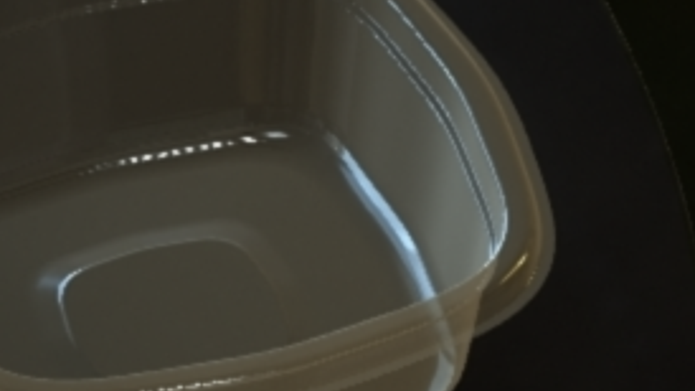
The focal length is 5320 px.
How far into the scene is point (x=551, y=313), counting from the camera? Tell me briefly.
About 1.38 m.
Tell me how much more distant point (x=665, y=11) is than point (x=604, y=333). Tell me briefly.
0.55 m behind.
If I'm looking through this camera, how far away is point (x=569, y=201)? Tell me briefly.
Around 1.41 m.
How long would a straight line from point (x=569, y=201) to the clear plastic container seen at (x=49, y=189) be? Answer in a sentence.
That's roughly 0.14 m.
